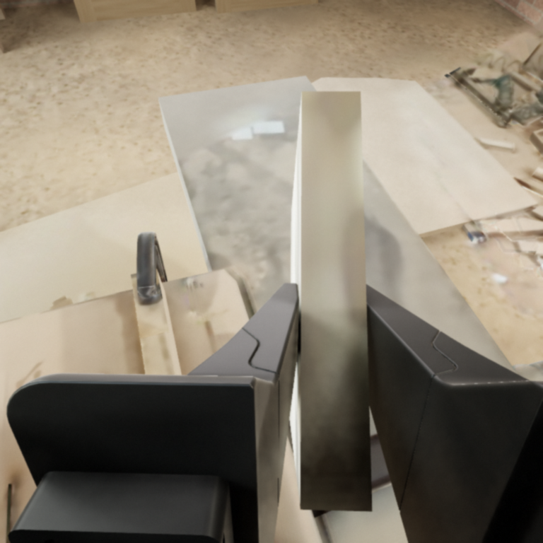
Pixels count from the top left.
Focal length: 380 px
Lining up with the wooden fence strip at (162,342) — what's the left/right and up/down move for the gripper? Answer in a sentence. Lining up the fingers on the wooden fence strip at (162,342) means moving them 13.1 cm to the left and 17.8 cm down.
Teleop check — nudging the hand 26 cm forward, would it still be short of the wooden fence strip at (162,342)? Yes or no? No.
